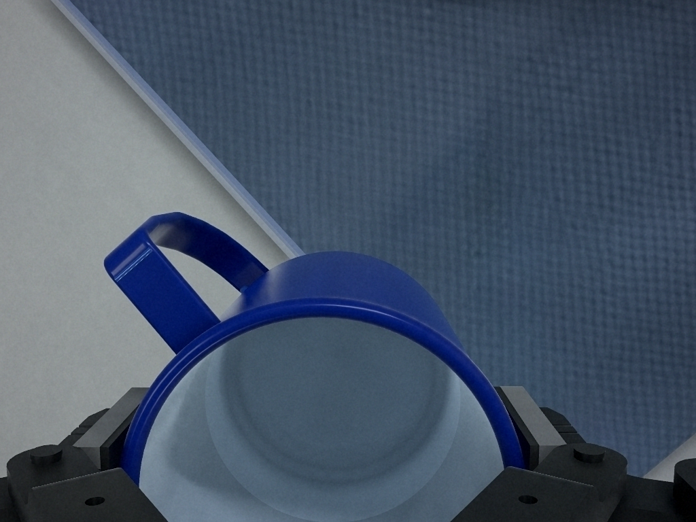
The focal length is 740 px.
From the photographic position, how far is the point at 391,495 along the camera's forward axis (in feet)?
0.654

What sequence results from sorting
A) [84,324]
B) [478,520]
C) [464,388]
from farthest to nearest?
[84,324], [464,388], [478,520]

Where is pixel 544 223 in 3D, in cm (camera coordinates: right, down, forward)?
(9.7, -1.8, 36.1)

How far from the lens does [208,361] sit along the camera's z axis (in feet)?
0.599

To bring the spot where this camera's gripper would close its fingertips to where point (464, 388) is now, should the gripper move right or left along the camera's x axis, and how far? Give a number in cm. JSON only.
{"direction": "right", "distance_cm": 3.2}

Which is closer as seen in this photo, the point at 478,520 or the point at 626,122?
the point at 478,520

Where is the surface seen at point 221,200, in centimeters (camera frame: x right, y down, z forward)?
(-6.6, -3.1, 38.4)

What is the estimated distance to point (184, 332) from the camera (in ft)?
0.450

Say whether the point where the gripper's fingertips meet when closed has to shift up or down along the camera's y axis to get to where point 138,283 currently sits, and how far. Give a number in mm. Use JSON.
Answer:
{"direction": "up", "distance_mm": 33}

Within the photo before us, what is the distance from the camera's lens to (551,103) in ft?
1.162

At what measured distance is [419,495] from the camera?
18.9 cm

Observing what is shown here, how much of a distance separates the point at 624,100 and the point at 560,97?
0.101 feet

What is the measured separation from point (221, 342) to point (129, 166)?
278 mm

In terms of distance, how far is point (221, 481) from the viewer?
0.183 m

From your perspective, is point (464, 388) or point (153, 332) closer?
point (464, 388)

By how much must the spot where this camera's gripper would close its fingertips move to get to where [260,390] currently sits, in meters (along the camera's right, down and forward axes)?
(-0.021, 0.000, 0.048)

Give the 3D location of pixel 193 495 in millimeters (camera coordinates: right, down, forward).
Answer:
(-34, 52, 163)

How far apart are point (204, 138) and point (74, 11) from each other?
86 mm

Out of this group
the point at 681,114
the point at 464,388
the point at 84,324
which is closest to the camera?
the point at 464,388

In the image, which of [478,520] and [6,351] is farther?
[6,351]

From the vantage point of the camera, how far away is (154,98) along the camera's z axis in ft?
1.175

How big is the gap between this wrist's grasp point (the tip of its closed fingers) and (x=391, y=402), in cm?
5.1

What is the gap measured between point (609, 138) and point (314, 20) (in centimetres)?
15.3

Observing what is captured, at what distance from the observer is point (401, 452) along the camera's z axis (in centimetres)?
21.5

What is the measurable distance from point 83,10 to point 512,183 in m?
0.223

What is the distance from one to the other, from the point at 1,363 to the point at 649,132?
1.161 ft

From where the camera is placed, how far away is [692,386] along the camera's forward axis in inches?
14.55
